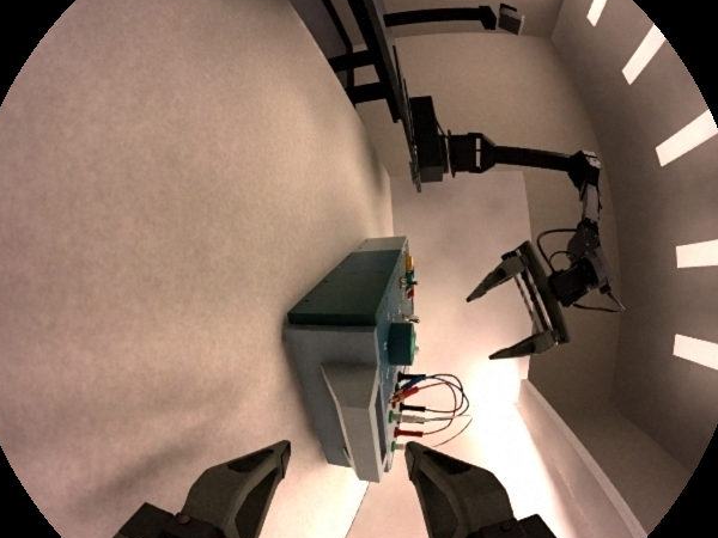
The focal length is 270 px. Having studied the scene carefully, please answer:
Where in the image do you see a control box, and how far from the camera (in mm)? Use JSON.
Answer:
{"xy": [376, 292], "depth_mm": 240}

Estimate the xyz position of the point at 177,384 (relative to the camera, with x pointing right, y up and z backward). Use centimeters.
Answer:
(-9.5, -6.0, -11.1)

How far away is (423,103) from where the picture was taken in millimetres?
566

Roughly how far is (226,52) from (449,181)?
799 millimetres

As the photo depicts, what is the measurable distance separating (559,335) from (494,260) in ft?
1.78

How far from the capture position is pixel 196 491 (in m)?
0.07

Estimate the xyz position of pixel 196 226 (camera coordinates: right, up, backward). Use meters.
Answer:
(-0.093, 0.025, -0.134)

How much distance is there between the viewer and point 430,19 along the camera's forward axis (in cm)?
32.9

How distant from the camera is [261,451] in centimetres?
11.5

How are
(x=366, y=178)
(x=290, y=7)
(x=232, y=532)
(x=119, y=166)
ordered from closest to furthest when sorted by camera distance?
(x=232, y=532) < (x=119, y=166) < (x=290, y=7) < (x=366, y=178)

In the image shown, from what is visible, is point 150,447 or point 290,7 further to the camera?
point 290,7

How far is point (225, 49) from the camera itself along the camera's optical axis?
0.451 ft

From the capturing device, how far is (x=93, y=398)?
0.06m

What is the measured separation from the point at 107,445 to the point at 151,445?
0.03m

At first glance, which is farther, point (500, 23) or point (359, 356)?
point (500, 23)

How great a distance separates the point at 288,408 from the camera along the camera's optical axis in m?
0.22

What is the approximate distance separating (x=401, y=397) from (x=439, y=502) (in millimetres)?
153

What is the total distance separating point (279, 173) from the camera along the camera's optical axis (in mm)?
223
